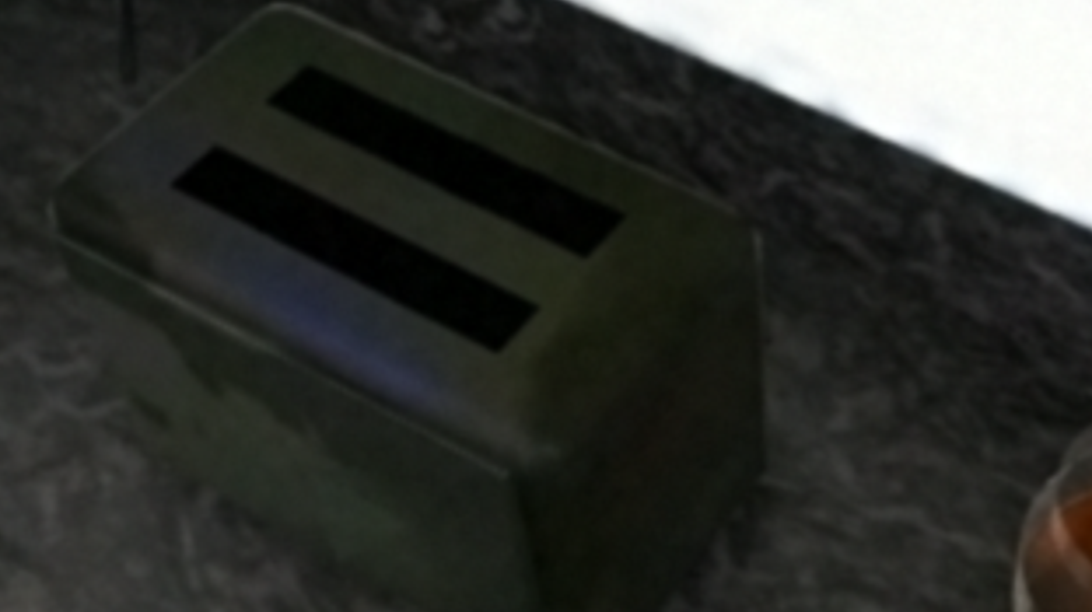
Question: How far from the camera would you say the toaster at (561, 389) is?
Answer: approximately 756 millimeters

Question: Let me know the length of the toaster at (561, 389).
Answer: approximately 314 millimeters

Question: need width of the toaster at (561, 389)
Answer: approximately 222 millimeters

